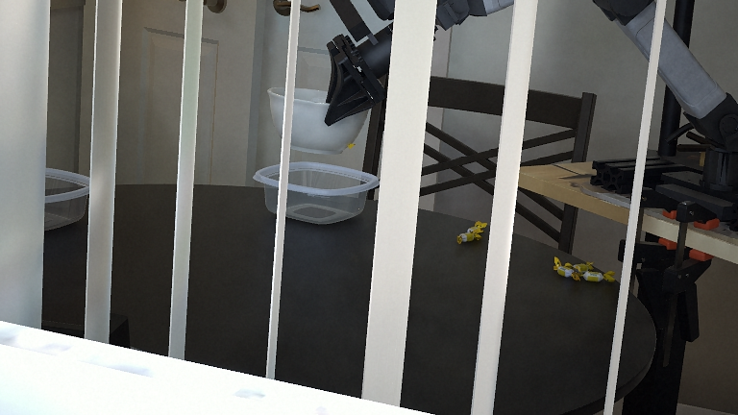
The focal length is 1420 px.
Depth-wise, of the chair at (x=566, y=114) and the clear container at (x=319, y=184), the nearer is the clear container.
The image puts pixel (x=204, y=359) at a depth of 1.55 m.
The segment joining the chair at (x=566, y=114) and the clear container at (x=319, y=184) has a length of 0.66 m.
The distance between the lens and pixel (x=732, y=178) is 2.18 m.
Along the camera's viewing axis, pixel (x=370, y=246) is 2.05 m out.
The estimated depth of pixel (x=491, y=10) from the camera is 2.05 m.
Judging by eye, pixel (x=223, y=273) is 1.87 m from the camera.
The camera sees pixel (x=686, y=62) at a depth of 2.13 m.
